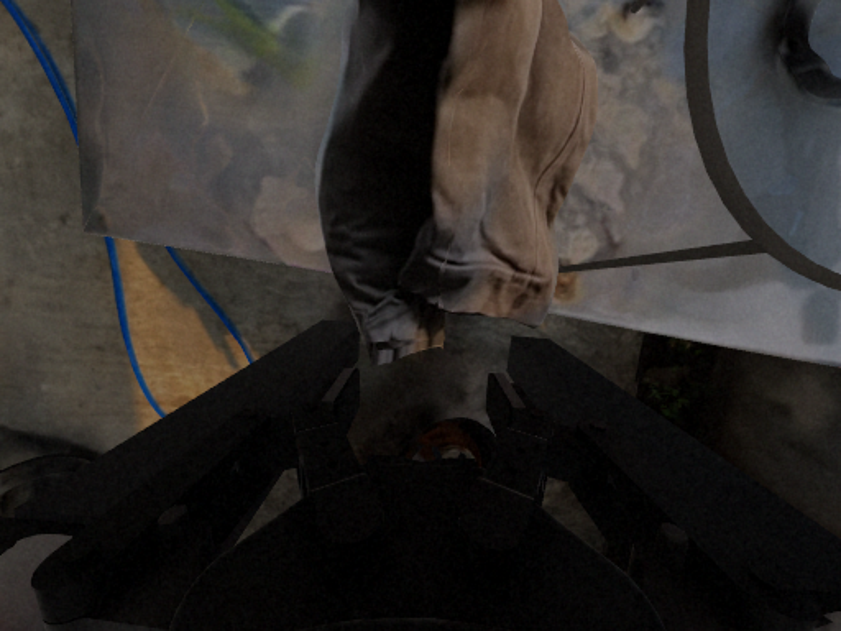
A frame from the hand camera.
Input: For the next grasp on the coiled belts, shift left or shift right?
Output: Pretty sure it's right.
Input: Between the spot at pixel (580, 104) and the spot at pixel (186, 437), which sits closer to the tool tip?
Output: That's the spot at pixel (580, 104).
Input: How far off is the spot at pixel (526, 322) from the hand's fingertips?
Output: 95mm from the fingertips.
Input: What forward advance puts the fingertips level with the coiled belts?
Output: Approx. 73mm.
Input: Teleop question: on the wrist feed, do I drive up or down to aim at the coiled belts?
Output: It has to go up to point at the coiled belts.
